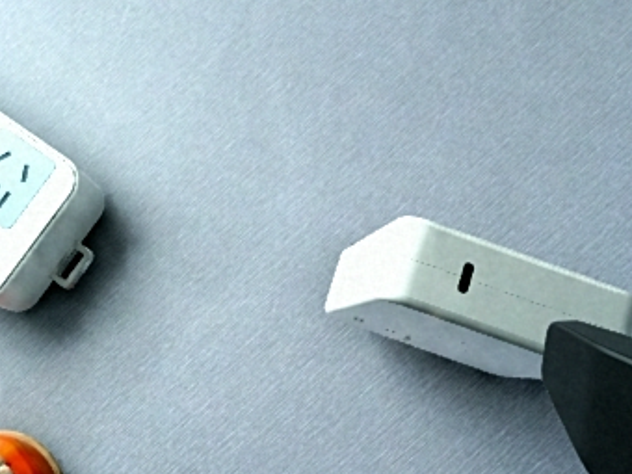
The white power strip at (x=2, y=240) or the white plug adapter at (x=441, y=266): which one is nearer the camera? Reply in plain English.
The nearer one is the white plug adapter.
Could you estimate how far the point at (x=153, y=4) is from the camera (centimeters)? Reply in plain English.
Roughly 33.7 cm.
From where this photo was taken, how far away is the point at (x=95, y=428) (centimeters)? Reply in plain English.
The point at (x=95, y=428) sits about 28.4 cm away.
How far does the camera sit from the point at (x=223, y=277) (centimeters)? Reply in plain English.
Roughly 29.6 cm.
